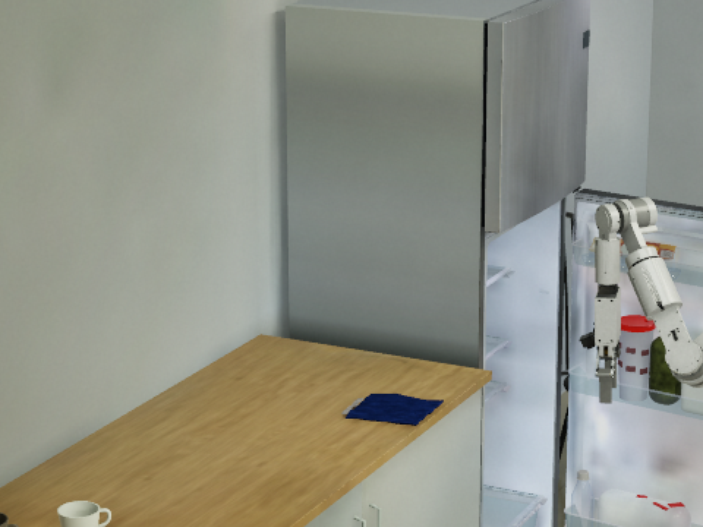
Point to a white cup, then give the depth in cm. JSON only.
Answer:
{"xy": [85, 514], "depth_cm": 388.0}

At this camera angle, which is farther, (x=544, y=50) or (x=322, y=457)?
(x=544, y=50)

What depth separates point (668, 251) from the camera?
16.516 feet

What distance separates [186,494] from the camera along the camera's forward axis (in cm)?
405.3

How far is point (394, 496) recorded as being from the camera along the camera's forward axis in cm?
438.9

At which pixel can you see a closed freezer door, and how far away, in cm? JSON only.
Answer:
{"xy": [542, 59], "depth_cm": 478.0}

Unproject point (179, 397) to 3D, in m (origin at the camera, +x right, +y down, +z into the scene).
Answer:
(-0.385, 0.299, 4.581)

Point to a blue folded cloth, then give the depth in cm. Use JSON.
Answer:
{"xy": [380, 409], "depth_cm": 448.4}

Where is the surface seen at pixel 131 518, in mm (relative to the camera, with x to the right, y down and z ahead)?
(-423, 491, 3936)

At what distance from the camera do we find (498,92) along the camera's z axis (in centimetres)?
462.4

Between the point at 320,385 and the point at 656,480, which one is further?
the point at 656,480

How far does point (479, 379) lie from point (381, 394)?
0.26m

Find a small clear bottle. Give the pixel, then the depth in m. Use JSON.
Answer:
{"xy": [588, 498], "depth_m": 5.263}

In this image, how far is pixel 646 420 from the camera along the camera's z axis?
5.23 metres

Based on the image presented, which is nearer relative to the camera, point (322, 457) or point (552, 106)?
point (322, 457)

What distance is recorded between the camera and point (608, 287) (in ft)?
12.67

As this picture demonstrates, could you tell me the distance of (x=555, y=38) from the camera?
190.46 inches

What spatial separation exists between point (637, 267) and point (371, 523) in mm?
883

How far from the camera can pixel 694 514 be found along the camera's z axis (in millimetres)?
5211

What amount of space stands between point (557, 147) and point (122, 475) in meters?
1.43

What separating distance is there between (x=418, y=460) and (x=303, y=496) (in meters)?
0.50
